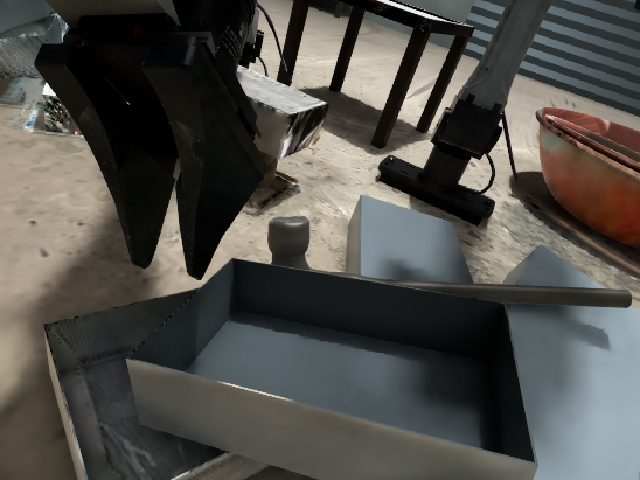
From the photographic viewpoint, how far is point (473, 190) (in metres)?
0.698

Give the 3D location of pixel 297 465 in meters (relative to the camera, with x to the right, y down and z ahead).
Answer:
(-0.012, 0.118, 0.214)

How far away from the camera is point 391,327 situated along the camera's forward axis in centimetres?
31.4

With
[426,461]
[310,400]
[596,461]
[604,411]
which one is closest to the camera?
[426,461]

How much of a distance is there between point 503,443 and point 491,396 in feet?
0.160

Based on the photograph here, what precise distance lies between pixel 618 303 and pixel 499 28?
413mm

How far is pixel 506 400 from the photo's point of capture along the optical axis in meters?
0.235

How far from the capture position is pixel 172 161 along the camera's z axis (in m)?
0.276

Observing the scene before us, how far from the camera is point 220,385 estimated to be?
0.677 feet

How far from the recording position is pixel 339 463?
204 mm

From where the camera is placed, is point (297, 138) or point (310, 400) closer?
point (310, 400)

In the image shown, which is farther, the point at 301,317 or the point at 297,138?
the point at 297,138

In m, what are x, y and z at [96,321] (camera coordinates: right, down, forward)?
(-0.155, 0.057, 0.280)

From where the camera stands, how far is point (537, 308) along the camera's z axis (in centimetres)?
35.2

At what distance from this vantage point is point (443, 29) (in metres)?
0.804

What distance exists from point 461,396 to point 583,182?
64.7 centimetres

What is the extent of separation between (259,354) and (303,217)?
0.113 m
